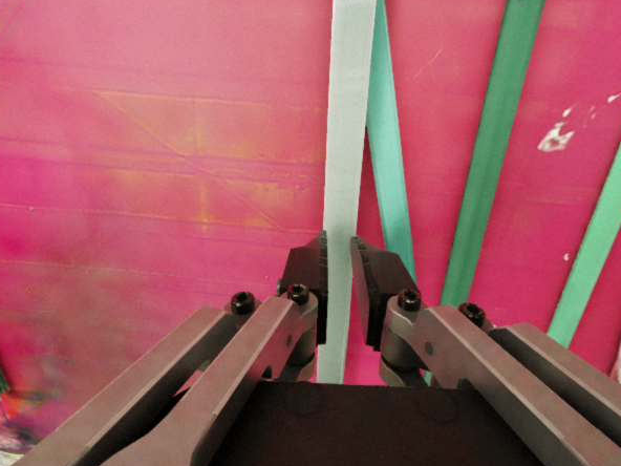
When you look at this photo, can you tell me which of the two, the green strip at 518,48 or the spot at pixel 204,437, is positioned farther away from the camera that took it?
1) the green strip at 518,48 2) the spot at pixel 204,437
1
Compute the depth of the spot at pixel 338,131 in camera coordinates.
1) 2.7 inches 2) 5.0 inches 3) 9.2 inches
2
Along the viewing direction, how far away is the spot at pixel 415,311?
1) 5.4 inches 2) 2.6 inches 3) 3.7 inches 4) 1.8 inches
2
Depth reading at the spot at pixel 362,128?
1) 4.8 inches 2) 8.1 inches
1
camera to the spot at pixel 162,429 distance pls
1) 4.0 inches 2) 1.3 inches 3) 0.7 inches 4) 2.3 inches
2
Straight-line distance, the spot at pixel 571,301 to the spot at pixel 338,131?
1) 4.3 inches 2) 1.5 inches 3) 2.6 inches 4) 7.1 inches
4
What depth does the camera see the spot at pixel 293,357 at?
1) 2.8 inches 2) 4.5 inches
1
